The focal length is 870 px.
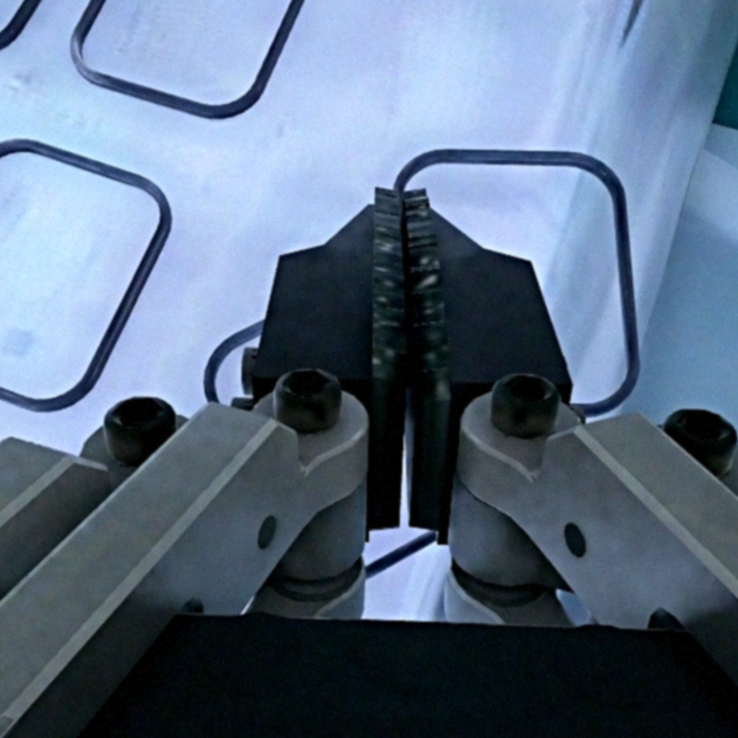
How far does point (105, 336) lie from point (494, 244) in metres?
0.07

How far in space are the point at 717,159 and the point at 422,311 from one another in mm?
149

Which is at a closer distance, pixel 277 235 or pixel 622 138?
pixel 277 235

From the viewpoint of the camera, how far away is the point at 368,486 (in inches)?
3.34

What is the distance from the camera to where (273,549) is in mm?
63

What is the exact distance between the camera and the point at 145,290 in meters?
0.14

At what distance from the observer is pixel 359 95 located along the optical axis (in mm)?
154

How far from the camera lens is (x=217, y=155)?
150 millimetres

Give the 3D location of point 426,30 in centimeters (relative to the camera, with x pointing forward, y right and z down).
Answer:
(15.8, 1.0, -6.2)

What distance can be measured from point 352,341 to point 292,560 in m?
0.02

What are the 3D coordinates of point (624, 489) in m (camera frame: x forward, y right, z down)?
(0.054, 0.016, 0.008)

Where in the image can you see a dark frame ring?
(625, 269)

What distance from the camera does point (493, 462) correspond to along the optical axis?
68mm

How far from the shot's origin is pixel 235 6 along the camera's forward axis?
160mm

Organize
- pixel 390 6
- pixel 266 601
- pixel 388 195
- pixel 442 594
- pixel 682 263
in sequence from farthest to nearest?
pixel 682 263, pixel 390 6, pixel 442 594, pixel 388 195, pixel 266 601

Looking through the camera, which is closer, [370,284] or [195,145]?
[370,284]

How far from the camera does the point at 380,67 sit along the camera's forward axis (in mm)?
156

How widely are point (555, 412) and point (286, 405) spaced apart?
21 millimetres
